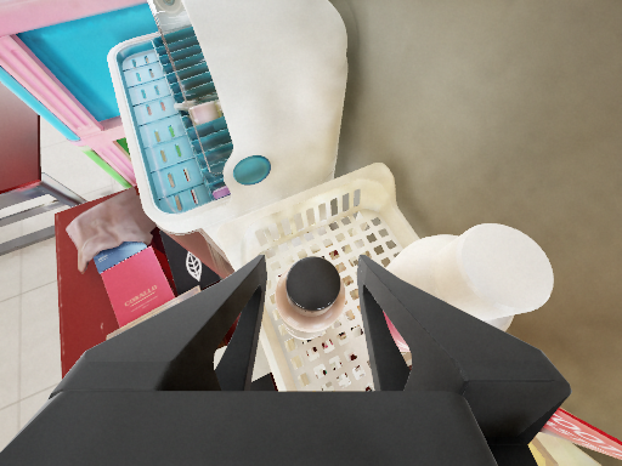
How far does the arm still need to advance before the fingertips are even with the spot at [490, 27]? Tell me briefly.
2.8 inches more.
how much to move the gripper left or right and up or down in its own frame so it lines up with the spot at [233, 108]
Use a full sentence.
Move the gripper 2.4 inches to the left and 2.2 inches up.
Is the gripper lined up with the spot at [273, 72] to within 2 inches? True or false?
False.
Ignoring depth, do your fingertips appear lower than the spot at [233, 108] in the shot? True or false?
True.
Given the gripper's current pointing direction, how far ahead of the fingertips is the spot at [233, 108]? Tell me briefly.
Looks like 4.7 inches.
